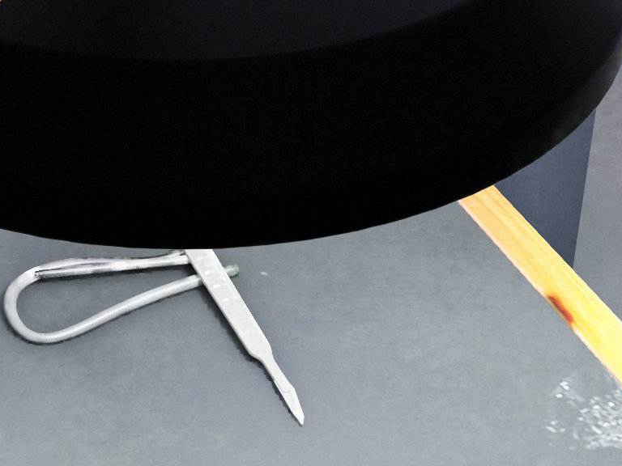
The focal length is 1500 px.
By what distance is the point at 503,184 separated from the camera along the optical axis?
3.291ft

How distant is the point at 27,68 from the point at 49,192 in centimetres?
2.9

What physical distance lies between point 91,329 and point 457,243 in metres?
0.175

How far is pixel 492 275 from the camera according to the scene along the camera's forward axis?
0.682 m

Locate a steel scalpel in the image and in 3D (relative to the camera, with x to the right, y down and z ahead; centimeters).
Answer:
(247,332), at (-2.7, 4.2, 63.9)

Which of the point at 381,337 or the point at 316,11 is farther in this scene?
the point at 381,337

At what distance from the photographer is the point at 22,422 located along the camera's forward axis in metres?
0.604

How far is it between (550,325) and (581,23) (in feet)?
0.993

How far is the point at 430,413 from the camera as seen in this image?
2.005 ft

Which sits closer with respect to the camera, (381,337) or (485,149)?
(485,149)

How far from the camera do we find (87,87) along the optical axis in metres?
0.327

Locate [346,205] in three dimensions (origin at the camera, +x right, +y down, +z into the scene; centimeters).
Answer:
(0.8, -0.6, 32.9)

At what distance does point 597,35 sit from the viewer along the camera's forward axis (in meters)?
0.371

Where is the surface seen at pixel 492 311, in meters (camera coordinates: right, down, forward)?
(0.080, 0.034, 0.662)

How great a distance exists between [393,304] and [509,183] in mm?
351

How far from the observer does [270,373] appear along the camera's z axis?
62.2cm

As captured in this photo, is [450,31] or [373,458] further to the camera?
[373,458]

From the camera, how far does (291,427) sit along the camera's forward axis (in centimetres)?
60.3
